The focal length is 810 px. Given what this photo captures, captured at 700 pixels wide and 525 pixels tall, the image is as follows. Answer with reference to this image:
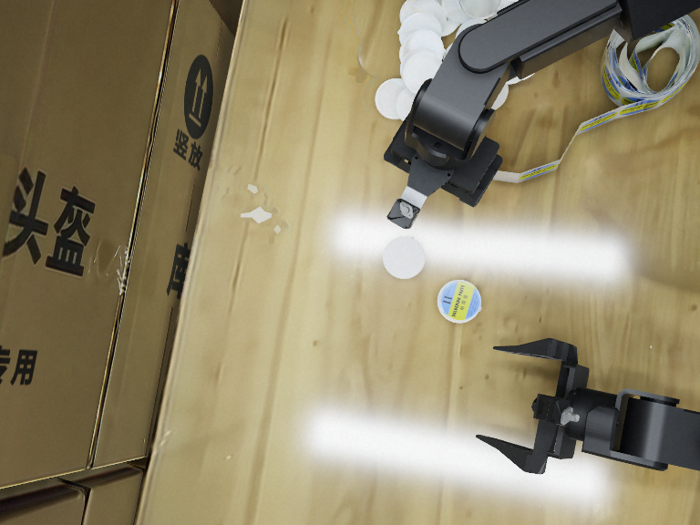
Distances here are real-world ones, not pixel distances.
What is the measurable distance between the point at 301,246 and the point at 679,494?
55.0 centimetres

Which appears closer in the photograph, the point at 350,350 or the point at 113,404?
the point at 113,404

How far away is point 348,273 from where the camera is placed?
1.070 metres

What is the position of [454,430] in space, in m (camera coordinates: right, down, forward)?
(0.130, 0.210, 1.026)

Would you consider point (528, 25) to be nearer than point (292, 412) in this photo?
Yes

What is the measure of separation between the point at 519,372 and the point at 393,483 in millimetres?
211

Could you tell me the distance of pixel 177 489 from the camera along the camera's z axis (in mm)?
1067

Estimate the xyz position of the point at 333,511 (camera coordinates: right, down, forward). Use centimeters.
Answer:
(-2.2, 31.7, 103.5)

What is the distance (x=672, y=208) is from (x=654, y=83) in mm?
160

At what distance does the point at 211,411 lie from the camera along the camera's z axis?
1074 millimetres

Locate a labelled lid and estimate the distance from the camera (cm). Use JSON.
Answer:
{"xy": [464, 300], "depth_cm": 103.7}

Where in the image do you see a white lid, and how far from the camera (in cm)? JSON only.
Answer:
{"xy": [427, 5], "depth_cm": 106.9}

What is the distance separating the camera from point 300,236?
1.086 metres

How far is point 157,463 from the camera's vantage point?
3.530 ft

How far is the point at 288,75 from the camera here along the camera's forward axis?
1117 millimetres

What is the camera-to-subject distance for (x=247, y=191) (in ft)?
3.624

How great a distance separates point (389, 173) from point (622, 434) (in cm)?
43.4

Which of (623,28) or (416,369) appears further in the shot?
(416,369)

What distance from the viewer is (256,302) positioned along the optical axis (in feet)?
3.555
